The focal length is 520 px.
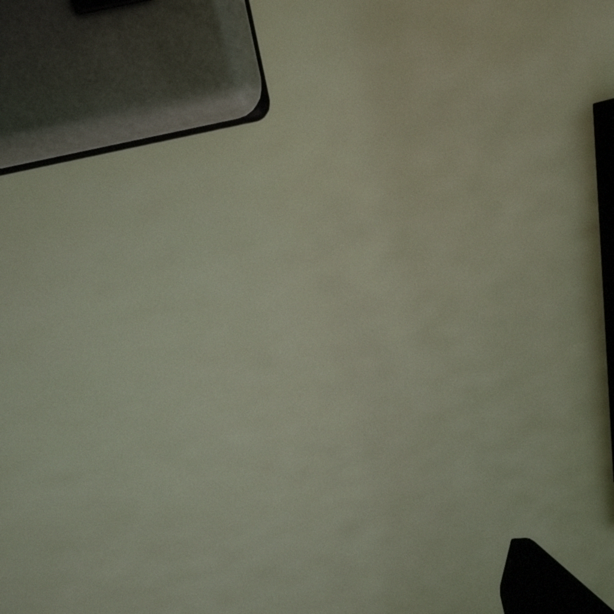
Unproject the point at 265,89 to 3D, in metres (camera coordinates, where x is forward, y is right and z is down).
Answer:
(0.706, -0.057, -0.298)

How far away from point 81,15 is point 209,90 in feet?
0.52

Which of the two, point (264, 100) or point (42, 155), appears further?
point (264, 100)

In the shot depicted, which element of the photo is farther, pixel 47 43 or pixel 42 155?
pixel 42 155

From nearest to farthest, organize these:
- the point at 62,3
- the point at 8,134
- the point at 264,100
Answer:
the point at 62,3
the point at 8,134
the point at 264,100

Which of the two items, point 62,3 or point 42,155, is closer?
point 62,3

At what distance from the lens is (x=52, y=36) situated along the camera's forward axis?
0.58 metres

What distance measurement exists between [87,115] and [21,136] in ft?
0.27

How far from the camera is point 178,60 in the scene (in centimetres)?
59.9

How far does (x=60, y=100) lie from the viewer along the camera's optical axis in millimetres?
603

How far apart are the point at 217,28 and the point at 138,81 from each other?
110 mm

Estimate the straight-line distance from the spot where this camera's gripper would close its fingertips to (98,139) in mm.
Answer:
649

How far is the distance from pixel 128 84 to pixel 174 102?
5.5 cm

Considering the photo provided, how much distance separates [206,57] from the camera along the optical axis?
601 mm

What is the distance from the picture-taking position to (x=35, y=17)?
575 millimetres

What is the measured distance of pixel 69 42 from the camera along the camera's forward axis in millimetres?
585

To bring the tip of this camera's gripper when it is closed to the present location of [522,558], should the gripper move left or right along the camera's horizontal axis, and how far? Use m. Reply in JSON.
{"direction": "right", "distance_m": 0.045}

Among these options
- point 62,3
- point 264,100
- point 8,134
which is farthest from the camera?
point 264,100

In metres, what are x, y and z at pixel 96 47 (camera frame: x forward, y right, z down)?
(0.589, -0.240, -0.296)

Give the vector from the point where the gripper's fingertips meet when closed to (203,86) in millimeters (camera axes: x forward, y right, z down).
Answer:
(521, -112, -305)

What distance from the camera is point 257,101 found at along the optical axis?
2.135 ft

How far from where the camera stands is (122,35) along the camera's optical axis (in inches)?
23.11

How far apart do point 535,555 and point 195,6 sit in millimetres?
651

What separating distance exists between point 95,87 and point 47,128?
76 mm

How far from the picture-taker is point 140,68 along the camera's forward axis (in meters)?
0.60

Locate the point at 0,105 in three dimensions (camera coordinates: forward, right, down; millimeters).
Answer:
(600, -357, -234)
